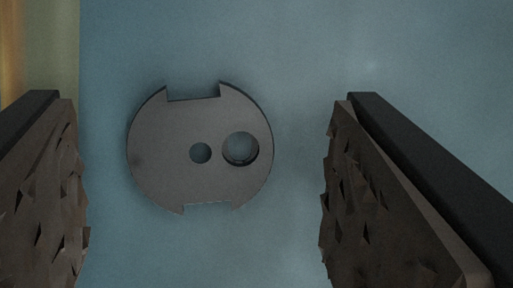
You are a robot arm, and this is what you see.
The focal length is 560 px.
> How far does the camera sit from the notched disc?
about 9.1 cm
> how far ahead along the gripper direction is the surface at (224, 53)
about 1.3 cm
> how much further does the gripper need to advance to be level with the surface at (500, 116)
about 1.3 cm
> Quick one: lateral offset from the jaws to the notched disc?
0.8 cm to the left
> Tell me whether the surface at (500, 116) sits left of the fingers.
no
> Where does the surface at (19, 27) sit, left or right, with respect to the gripper?
left
